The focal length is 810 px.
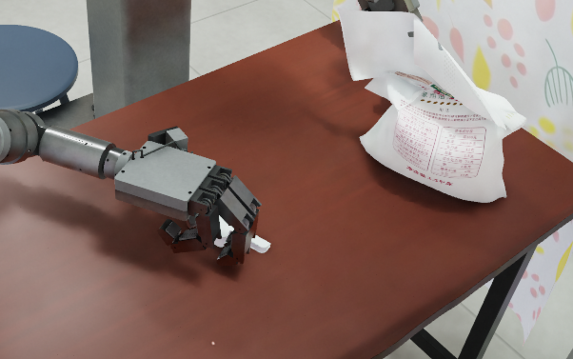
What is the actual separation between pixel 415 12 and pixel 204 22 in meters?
1.596

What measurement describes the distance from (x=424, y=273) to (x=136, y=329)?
40.8 cm

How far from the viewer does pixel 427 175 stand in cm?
121.5

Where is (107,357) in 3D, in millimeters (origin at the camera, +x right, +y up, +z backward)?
(-221, -219, -995)

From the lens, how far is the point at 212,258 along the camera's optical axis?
3.699 feet

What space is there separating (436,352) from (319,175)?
2.183ft

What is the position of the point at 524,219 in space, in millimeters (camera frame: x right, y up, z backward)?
(369, -62, -1251)

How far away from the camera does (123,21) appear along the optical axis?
4.430ft

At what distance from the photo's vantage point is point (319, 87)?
1.437 metres

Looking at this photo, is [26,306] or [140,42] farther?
[140,42]

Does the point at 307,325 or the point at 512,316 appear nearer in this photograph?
the point at 307,325

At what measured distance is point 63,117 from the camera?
70.49 inches

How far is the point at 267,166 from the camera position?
127.5 cm

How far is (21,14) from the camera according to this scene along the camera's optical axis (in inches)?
109.29

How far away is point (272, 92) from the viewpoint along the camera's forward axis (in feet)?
4.628

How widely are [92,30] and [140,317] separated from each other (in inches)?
24.57

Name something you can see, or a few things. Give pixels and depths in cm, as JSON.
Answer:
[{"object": "white flour bag", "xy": [450, 133], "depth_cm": 118.3}]

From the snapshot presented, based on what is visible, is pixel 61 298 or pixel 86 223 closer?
pixel 61 298
